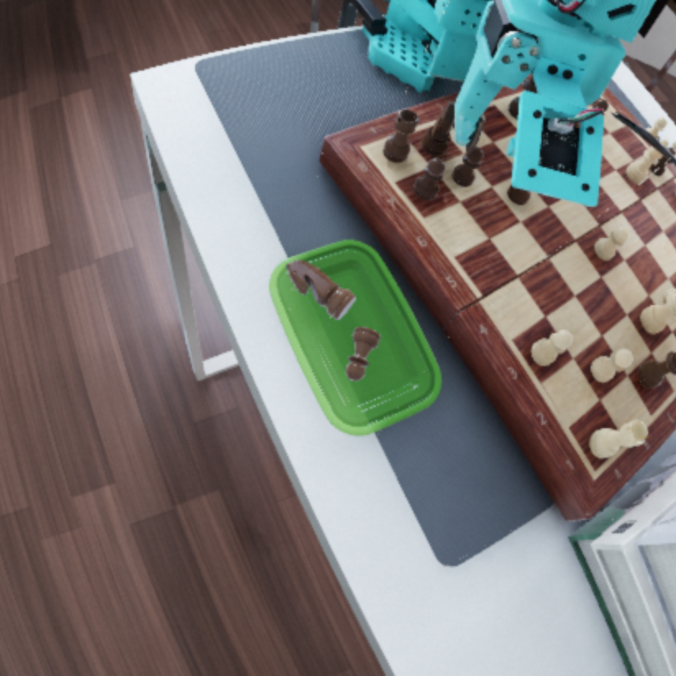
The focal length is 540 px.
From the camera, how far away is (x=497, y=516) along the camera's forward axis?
0.29m

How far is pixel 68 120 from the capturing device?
1.21 metres

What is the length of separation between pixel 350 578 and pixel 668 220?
35.2 centimetres

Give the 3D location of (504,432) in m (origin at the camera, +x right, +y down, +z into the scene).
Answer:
(0.099, 0.056, 0.311)

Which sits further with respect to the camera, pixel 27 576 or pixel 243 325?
pixel 27 576

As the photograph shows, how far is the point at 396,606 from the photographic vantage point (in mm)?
266

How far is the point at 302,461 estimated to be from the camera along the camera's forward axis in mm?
286

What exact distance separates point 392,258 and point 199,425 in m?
0.77

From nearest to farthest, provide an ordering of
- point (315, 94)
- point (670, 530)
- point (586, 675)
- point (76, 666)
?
1. point (670, 530)
2. point (586, 675)
3. point (315, 94)
4. point (76, 666)

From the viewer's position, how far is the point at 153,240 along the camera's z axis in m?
1.13

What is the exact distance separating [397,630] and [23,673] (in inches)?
36.51

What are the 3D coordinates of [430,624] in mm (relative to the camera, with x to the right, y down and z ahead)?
(51, 156, 265)

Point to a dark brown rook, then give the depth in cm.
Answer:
(392, 150), 32.8 cm

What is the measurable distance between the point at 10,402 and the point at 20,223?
1.398 ft

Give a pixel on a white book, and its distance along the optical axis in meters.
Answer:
(619, 566), 0.246 meters

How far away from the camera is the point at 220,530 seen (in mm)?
943

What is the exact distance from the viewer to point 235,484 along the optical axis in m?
0.98

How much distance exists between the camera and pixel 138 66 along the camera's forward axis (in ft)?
4.31
